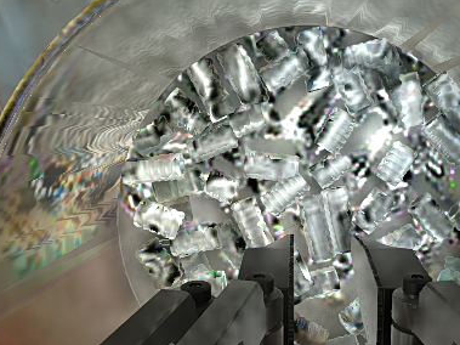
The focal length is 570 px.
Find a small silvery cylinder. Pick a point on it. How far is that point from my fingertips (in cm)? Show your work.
Where the fingertips would meet: pixel (322, 242), depth ≈ 18.6 cm
Small silvery cylinder: pixel (317, 216), depth ≈ 19.7 cm
Ahead = object depth - fingertip depth = 19.7 - 18.6 = 1.1 cm
Right of the fingertips ≈ -0.1 cm
Down from the fingertips ≈ -0.7 cm
Total distance = √(ahead² + right² + down²) = √(1.1² + (-0.1)² + (-0.7)²) = 1.3 cm
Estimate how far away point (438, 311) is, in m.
0.102
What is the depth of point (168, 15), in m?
0.146
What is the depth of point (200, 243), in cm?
18.8
